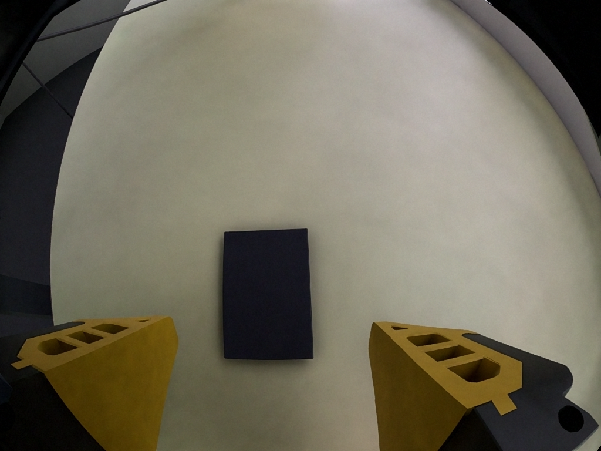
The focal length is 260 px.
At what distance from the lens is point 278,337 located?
12.4cm

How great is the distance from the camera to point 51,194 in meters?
1.00

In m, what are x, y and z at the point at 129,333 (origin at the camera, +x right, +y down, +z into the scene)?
(-0.049, 0.031, 0.058)

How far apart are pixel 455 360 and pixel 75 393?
0.08 m

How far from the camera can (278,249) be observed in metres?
0.14

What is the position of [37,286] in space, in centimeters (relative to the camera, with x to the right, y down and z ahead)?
(-34.6, 8.0, 20.3)

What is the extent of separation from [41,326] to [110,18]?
1536 millimetres

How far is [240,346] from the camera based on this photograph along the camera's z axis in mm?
122

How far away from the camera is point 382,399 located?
0.06 metres

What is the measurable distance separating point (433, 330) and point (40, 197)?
1.91 metres

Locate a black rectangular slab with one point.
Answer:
[256, 313]

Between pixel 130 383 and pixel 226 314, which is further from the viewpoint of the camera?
pixel 226 314

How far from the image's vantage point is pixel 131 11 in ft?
0.41

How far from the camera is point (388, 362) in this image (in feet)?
0.21

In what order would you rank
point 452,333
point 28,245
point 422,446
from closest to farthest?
point 422,446, point 452,333, point 28,245

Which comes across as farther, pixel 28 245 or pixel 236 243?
pixel 28 245

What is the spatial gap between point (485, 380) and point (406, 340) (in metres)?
0.03

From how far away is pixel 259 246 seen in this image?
0.14m
